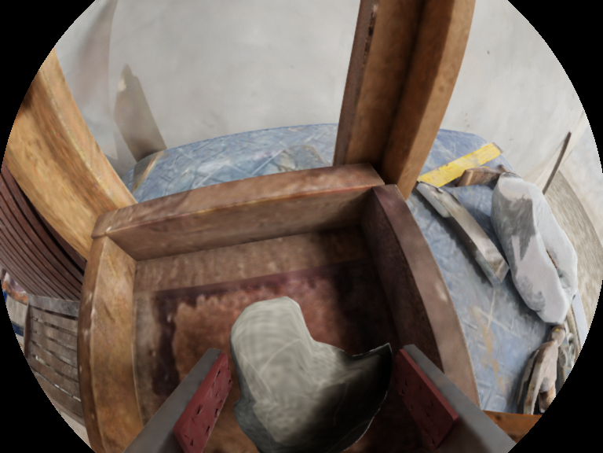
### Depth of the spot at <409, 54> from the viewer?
Roughly 9.2 cm

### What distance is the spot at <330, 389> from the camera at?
Roughly 6.2 cm

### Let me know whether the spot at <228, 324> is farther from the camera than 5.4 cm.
Yes

